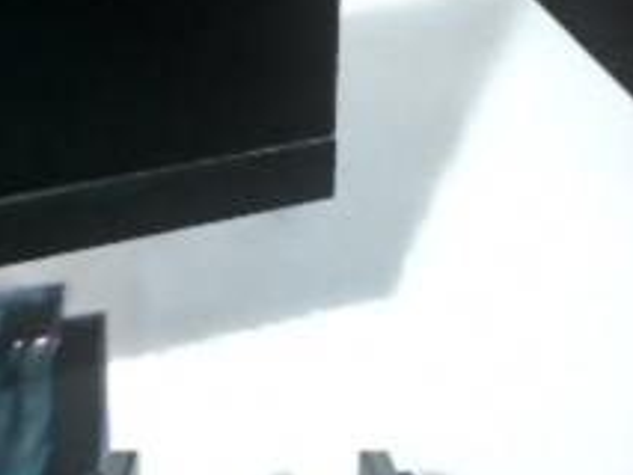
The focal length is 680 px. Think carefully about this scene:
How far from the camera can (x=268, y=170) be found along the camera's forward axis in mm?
233

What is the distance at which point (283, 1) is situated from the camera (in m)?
0.199

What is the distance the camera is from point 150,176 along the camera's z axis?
0.710ft

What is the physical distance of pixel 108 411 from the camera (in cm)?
34.5

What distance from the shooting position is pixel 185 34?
0.635 feet

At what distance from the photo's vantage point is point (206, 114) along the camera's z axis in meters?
0.214

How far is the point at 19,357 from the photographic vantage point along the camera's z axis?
357mm

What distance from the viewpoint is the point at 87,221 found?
21.8 centimetres

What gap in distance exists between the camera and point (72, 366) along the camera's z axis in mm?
357
